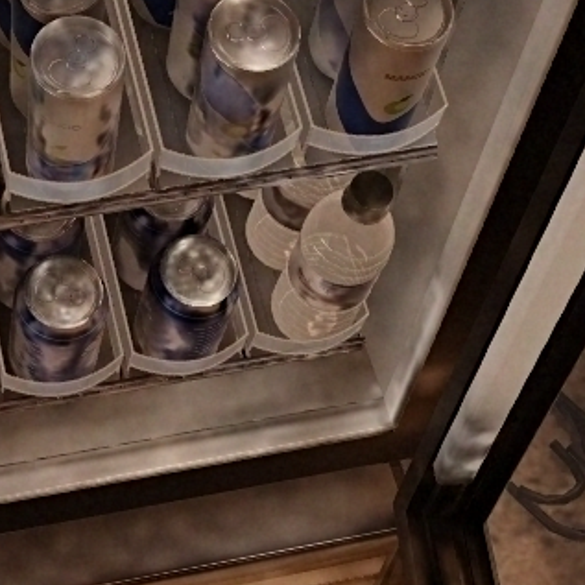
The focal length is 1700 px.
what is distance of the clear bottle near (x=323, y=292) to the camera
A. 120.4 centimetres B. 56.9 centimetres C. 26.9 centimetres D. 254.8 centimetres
A

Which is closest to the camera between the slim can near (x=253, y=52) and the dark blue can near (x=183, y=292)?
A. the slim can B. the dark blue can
A

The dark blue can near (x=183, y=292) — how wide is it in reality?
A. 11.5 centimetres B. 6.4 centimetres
B

